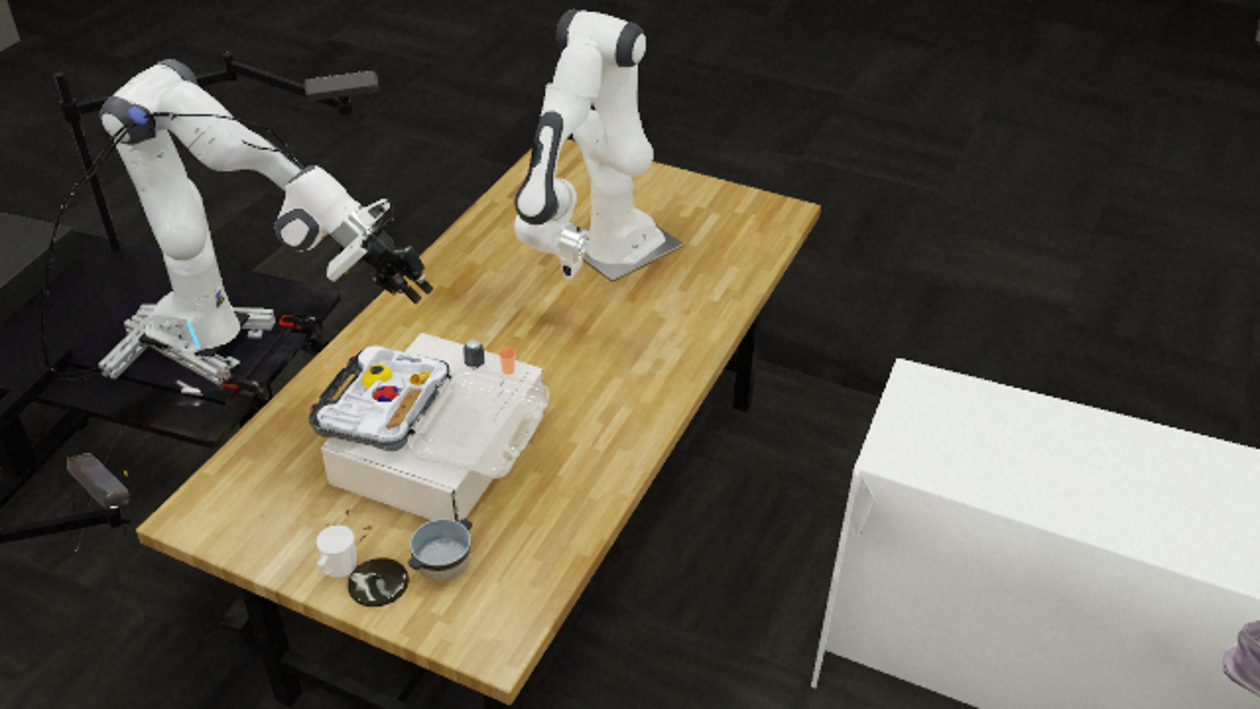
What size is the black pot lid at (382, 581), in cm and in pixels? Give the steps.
True size: about 12.1 cm
Edge pixels: (348, 581), (409, 581)
Size in pixels = 409 - 348 = 61 px
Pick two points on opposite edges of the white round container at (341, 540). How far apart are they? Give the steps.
True size: about 10.3 cm
Edge pixels: (336, 526), (336, 577)
Size in pixels = 577 - 526 = 51 px
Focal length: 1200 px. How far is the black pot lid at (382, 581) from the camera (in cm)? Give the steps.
Depth = focal length * true size / size in pixels = 1200 * 12.1 / 61 = 238.0 cm
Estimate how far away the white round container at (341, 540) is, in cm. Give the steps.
Depth = focal length * true size / size in pixels = 1200 * 10.3 / 51 = 242.4 cm
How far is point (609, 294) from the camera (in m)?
3.172
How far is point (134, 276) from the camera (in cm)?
318.3
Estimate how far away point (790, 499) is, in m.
3.617
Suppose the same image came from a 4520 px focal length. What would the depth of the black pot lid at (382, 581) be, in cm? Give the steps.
Depth = focal length * true size / size in pixels = 4520 * 12.1 / 61 = 896.6 cm
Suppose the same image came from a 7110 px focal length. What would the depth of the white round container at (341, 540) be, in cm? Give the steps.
Depth = focal length * true size / size in pixels = 7110 * 10.3 / 51 = 1435.9 cm
